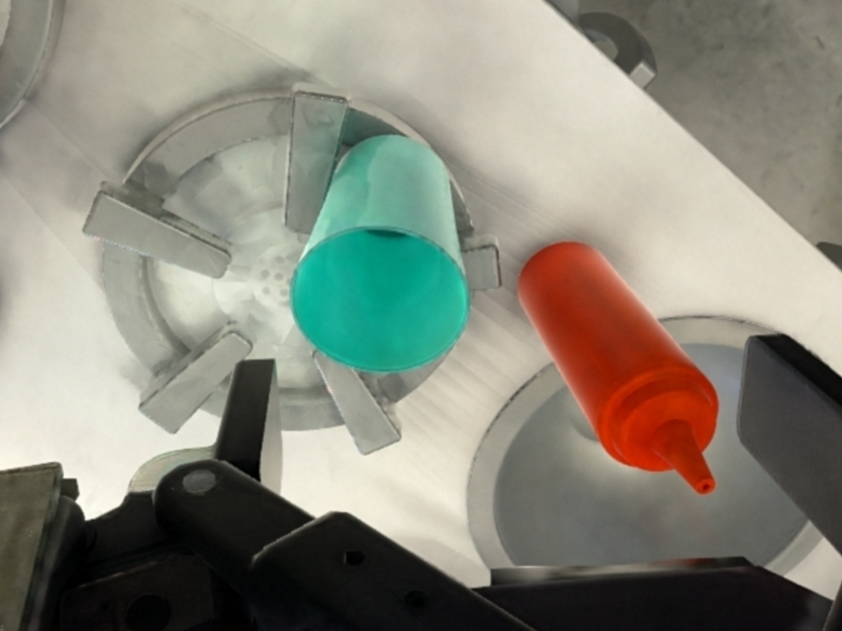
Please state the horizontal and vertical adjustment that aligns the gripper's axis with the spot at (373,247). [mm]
Left by 19 mm, then down by 15 mm.
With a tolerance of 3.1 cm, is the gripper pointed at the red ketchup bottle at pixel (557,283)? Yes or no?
No.
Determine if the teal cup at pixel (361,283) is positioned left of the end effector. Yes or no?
Yes.
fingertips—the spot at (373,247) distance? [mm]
Approx. 125 mm.
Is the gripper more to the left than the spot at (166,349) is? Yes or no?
No.
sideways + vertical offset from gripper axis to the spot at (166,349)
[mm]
Left by 93 mm, then down by 56 mm.
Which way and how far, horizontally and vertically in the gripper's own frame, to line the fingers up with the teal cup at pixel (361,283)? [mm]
Left by 23 mm, then down by 20 mm.
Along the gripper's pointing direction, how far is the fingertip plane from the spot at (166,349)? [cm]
Approx. 13.4 cm.
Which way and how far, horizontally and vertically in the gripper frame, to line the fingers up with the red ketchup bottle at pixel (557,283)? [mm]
Right by 44 mm, then down by 27 mm.
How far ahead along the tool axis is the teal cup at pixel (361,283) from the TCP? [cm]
Approx. 10.3 cm.
